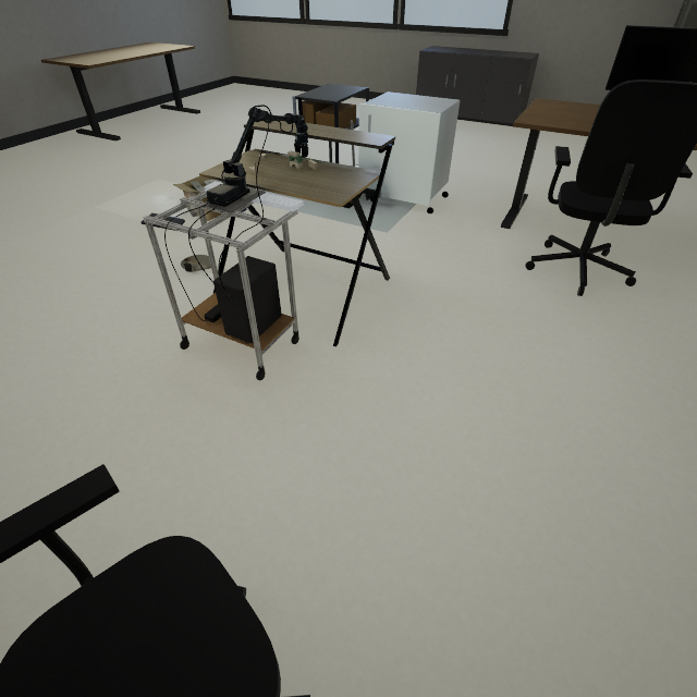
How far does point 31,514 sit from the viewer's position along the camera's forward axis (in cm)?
87.7

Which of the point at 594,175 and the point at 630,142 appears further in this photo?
the point at 594,175

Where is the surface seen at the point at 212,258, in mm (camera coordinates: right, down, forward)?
(-689, -457, 2269)

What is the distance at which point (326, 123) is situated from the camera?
3492 mm

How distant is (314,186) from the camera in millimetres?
2077

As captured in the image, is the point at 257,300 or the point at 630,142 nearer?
the point at 257,300

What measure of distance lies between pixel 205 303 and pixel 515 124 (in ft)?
7.36

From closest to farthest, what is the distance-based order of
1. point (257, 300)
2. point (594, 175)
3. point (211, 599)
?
point (211, 599) → point (257, 300) → point (594, 175)

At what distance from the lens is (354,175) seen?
7.155 feet

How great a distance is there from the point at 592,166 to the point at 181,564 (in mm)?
2503

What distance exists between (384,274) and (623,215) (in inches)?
52.12

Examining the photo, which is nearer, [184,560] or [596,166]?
[184,560]

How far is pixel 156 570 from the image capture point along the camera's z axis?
3.298 ft

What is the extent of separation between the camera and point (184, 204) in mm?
1996

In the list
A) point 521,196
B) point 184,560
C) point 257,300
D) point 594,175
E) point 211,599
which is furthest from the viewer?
point 521,196

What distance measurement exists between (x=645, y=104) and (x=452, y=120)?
1564mm

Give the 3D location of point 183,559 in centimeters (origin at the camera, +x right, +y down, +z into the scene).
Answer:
(-37.8, 48.3, 102.4)

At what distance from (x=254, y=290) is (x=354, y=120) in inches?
96.60

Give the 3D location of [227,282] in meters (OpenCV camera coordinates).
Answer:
(-0.521, -0.283, 1.914)

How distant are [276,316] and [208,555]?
4.313 ft

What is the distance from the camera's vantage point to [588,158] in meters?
2.26

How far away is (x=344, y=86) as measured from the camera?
146.39 inches

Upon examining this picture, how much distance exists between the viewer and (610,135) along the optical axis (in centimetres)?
215.2
